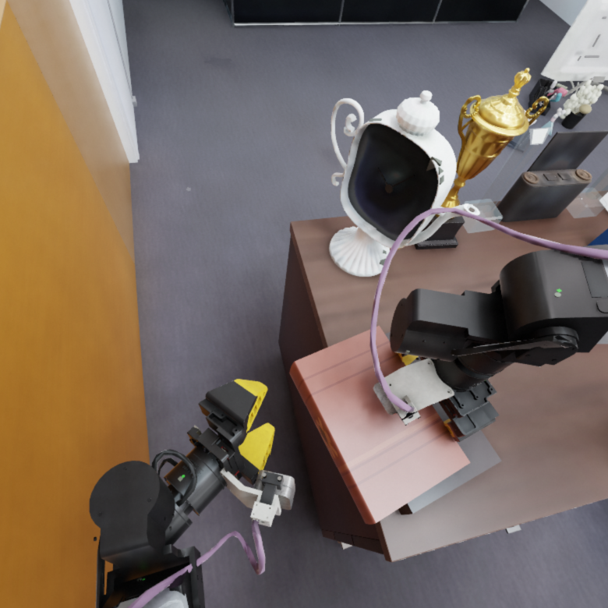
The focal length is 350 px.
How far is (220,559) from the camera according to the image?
895mm

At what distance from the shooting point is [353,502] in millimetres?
571

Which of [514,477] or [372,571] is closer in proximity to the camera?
[514,477]

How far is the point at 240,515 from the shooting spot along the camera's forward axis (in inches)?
37.66

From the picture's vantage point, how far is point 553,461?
53.0 cm

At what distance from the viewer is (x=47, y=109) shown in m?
0.797

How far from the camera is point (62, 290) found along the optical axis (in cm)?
66.4

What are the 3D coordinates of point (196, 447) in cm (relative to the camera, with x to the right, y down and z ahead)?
(-12.6, 16.7, 39.4)

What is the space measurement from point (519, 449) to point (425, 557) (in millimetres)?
653

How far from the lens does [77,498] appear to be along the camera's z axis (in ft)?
1.770

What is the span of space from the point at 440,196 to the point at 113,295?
2.921ft

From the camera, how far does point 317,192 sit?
1.710 m

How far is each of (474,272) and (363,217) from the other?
0.261 metres

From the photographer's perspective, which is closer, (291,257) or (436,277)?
(436,277)

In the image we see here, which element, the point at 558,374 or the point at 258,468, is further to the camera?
the point at 558,374

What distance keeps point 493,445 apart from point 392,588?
674mm

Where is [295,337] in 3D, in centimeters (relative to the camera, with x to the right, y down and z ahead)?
(-2.4, 8.9, 88.3)
